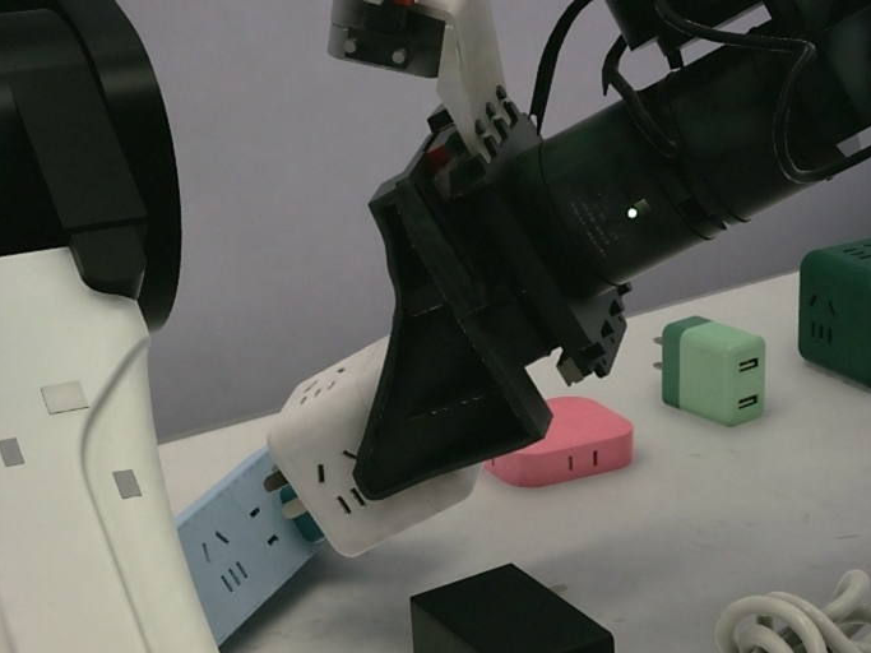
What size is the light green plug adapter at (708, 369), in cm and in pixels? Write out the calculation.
Actual span ≈ 5.1 cm
Edge pixels: (662, 354), (765, 388)
Span in pixels = √((765 - 662)² + (388 - 354)²) = 108 px
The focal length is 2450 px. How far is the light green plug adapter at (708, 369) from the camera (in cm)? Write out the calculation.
Distance from the camera = focal length · actual span / span in pixels = 2450 · 5.1 / 108 = 115.7 cm
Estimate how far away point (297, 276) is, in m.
1.194
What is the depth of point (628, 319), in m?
1.280
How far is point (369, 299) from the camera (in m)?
1.225
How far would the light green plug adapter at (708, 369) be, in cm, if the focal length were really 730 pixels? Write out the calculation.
Distance from the camera = focal length · actual span / span in pixels = 730 · 5.1 / 108 = 34.5 cm
